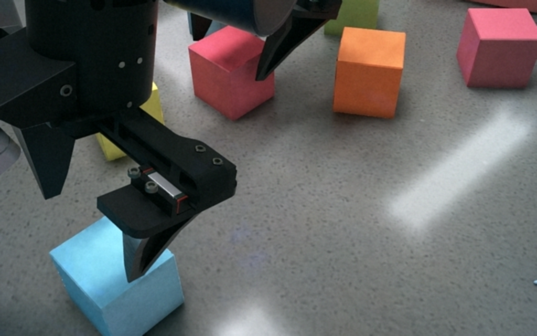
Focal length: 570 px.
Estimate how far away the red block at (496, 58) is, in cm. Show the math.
Physical span ≈ 7.6 cm
Opposite edges: (496, 8), (496, 87)
Apparent span = 87 - 8 = 79 px
Depth = focal length × physical span / apparent span = 570 × 7.6 / 79 = 54.8 cm
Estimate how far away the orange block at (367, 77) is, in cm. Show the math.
Physical span ≈ 7.9 cm
Opposite edges: (364, 115), (373, 30)
Apparent span = √((373 - 364)² + (115 - 30)²) = 85 px
Depth = focal length × physical span / apparent span = 570 × 7.9 / 85 = 53.0 cm
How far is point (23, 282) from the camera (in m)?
0.409
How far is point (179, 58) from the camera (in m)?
0.603
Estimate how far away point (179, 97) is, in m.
0.556
